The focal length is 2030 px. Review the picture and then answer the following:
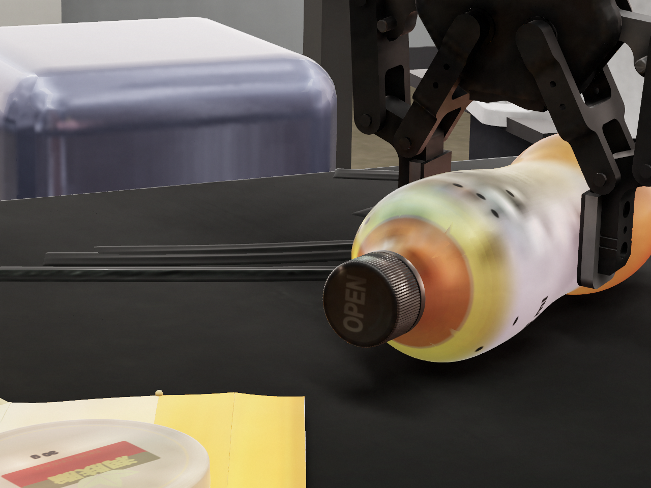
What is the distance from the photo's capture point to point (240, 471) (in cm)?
62.0

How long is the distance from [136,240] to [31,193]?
24.9cm

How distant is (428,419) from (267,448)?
7.4 cm

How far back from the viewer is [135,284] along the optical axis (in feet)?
2.77

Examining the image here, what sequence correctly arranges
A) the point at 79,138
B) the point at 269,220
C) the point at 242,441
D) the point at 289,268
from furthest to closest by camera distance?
the point at 79,138 → the point at 269,220 → the point at 289,268 → the point at 242,441

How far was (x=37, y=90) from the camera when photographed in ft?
3.73

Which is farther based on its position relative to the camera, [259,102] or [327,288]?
[259,102]

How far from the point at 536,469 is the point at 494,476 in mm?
15

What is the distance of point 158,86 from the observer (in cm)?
116.3

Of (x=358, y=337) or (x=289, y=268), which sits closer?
(x=358, y=337)

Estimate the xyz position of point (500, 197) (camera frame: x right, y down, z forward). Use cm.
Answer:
(6.3, -1.7, 73.2)

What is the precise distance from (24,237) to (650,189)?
282 millimetres

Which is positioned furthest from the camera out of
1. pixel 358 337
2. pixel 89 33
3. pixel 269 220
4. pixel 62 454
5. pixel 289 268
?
pixel 89 33

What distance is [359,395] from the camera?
0.71 m

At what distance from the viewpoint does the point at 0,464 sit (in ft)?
1.95

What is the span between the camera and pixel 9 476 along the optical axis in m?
0.58

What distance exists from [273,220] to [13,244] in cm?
12.5

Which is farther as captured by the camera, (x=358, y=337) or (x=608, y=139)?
(x=608, y=139)

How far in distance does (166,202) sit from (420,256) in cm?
29.6

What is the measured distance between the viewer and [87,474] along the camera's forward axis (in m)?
0.58

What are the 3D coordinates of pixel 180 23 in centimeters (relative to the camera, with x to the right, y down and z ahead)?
(-9.4, -14.3, 132.1)

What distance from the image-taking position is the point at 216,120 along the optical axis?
1.18 m

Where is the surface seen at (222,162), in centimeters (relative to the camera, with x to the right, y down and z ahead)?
(-6.0, -4.7, 118.4)
